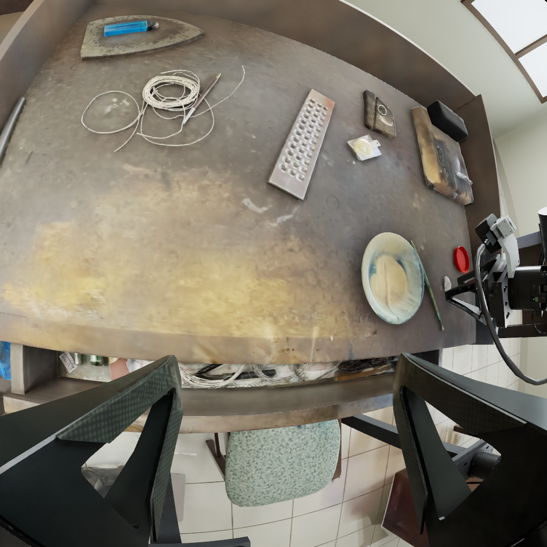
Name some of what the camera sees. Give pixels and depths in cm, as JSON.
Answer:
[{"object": "iron shaped plate", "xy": [96, 49], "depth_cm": 24.6}, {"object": "grey steel ring mandrel", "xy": [4, 134], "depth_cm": 19.0}, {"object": "oval dish", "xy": [384, 283], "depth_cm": 36.0}, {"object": "scorched rectangular slab", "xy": [433, 146], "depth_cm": 43.5}, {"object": "small clear packet", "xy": [369, 147], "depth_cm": 38.8}]

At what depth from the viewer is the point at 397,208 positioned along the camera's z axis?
404 mm

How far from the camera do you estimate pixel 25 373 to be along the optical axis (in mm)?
219

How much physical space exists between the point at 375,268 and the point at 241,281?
18.3 cm

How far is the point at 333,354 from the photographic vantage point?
32.0 centimetres

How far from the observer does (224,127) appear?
0.311 metres

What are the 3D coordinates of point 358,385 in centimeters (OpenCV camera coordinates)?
(14.7, 19.4, 44.3)

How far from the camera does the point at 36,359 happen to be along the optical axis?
0.250 meters

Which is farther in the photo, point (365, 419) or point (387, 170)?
point (365, 419)

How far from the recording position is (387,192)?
0.401 meters

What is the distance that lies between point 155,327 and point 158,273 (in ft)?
0.173

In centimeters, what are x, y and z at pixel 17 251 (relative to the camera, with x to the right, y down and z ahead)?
(-26.0, -2.2, 20.2)

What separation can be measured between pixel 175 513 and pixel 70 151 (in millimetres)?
506

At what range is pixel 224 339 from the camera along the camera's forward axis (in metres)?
0.275

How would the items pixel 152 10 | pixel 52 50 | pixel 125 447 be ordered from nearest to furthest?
pixel 52 50 < pixel 152 10 < pixel 125 447

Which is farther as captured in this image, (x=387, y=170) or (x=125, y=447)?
(x=125, y=447)

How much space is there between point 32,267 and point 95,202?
95 mm

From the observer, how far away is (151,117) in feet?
0.910
